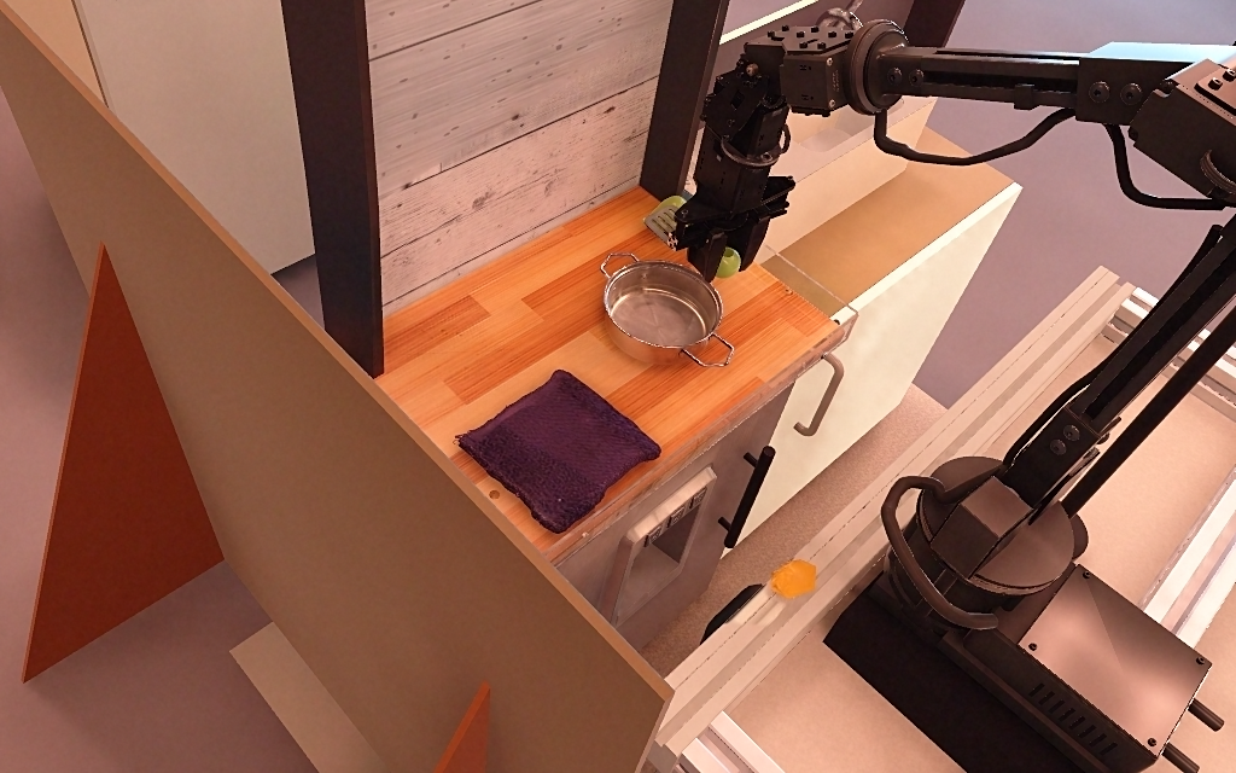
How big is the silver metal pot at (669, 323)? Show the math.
True size ≈ 9.7 cm
Edge pixels: (604, 306), (722, 312)
Size in pixels = sqrt((722 - 604)^2 + (312 - 306)^2) = 118 px
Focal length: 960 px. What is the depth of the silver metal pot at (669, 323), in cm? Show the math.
Depth = focal length * true size / size in pixels = 960 * 9.7 / 118 = 78.9 cm
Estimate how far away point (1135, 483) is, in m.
0.82
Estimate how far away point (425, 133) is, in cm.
66.5
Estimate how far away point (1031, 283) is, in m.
1.70
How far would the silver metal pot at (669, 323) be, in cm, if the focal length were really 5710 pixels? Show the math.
Depth = focal length * true size / size in pixels = 5710 * 9.7 / 118 = 469.4 cm
